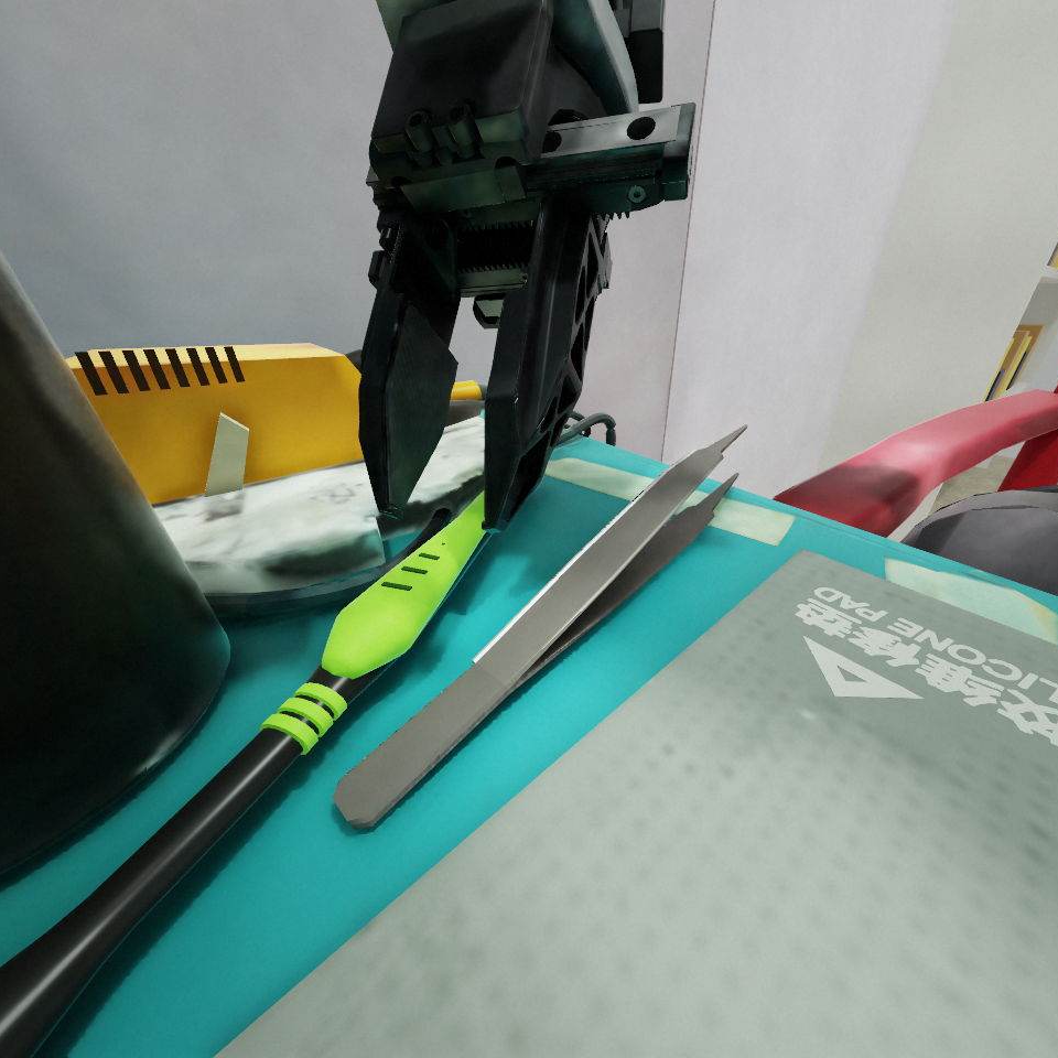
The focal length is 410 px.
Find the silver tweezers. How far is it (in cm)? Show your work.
Position in the image: (539, 636)
Endpoints: (347, 821), (700, 484)
Span in the image = sqrt((700 - 347)**2 + (821 - 484)**2) = 488 px
True span ~ 10.7 cm
Depth = focal length * true span / span in the image = 410 * 10.7 / 488 = 9.0 cm
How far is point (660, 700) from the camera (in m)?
0.078
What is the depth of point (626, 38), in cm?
10.6
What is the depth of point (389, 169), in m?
0.091
